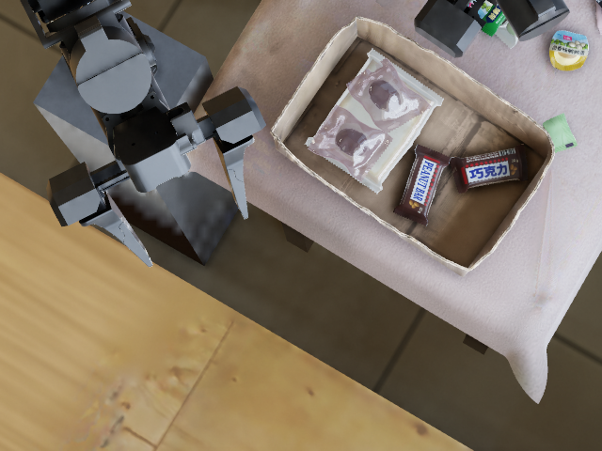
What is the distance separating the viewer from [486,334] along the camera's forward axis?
6.147 ft

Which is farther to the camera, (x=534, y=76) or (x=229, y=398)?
(x=229, y=398)

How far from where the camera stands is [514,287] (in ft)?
6.041

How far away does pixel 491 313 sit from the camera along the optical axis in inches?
72.50

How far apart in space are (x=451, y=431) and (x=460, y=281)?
2.377 feet

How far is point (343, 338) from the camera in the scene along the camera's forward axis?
2.559 meters

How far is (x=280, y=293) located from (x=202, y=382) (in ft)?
1.625

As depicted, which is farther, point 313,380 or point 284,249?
point 284,249

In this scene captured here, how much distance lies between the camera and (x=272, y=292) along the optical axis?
2.576 metres

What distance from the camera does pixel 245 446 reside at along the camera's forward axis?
6.824ft

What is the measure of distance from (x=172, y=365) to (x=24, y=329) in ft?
0.616

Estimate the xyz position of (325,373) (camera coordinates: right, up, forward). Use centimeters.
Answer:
(3.0, -18.0, 209.2)

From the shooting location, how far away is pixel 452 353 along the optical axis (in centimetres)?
254.7

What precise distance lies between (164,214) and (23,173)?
467 mm

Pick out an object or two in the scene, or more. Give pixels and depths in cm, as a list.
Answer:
- brown chocolate bar (422, 194): 183.9 cm
- egg snack pack (566, 46): 186.8 cm
- transparent snack bag (376, 88): 182.2 cm

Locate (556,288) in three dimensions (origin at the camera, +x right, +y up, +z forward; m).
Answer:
(0.273, -0.068, 1.841)

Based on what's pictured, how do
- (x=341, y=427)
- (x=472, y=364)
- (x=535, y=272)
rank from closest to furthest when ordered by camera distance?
(x=535, y=272), (x=341, y=427), (x=472, y=364)

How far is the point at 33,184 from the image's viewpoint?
8.604 ft
